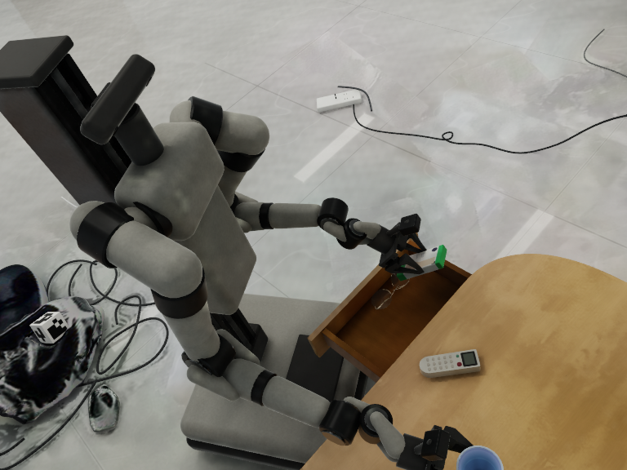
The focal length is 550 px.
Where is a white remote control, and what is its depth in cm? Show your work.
Location: (455, 361)
Edges: (419, 368), (479, 359)
Size in pixels = √((479 − 419)² + (368 − 359)²) = 61 px
Physical size ≈ 12.3 cm
Depth = focal length × physical size ÷ size in pixels = 550 × 12.3 ÷ 61 = 110.9 cm
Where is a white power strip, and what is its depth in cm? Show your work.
Location: (324, 105)
Edges: (316, 105), (360, 95)
Size in pixels = √((360 − 316)² + (105 − 95)²) = 45 px
Physical size ≈ 20.9 cm
Depth = focal length × physical size ÷ size in pixels = 550 × 20.9 ÷ 45 = 255.4 cm
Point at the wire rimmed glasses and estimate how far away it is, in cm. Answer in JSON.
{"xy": [382, 299], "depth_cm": 144.6}
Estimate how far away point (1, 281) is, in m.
2.218
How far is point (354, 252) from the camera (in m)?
2.003
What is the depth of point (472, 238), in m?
1.913
